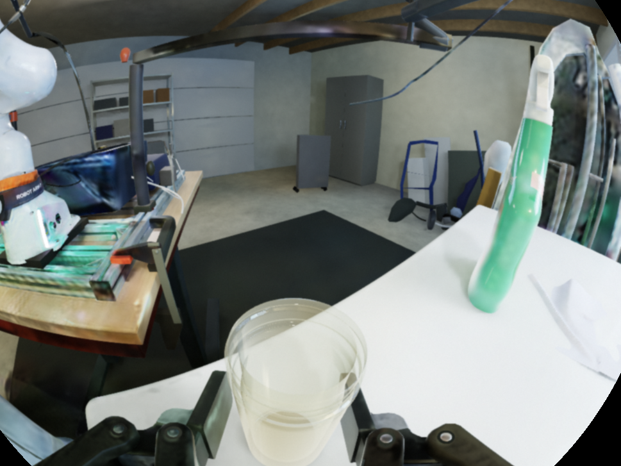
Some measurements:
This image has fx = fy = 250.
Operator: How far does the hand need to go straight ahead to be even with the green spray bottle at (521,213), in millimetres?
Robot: Approx. 61 millimetres.
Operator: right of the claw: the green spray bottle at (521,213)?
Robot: Yes.
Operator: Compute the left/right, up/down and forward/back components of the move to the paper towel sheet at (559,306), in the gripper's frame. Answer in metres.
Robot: Right: 0.33 metres; down: 0.04 metres; forward: 0.07 metres.
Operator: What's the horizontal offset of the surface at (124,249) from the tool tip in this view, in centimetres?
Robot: Left: 28 centimetres.
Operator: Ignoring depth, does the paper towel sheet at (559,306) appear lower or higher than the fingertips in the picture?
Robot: Higher.
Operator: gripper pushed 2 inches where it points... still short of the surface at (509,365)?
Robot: No.
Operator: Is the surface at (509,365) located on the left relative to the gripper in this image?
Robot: No.
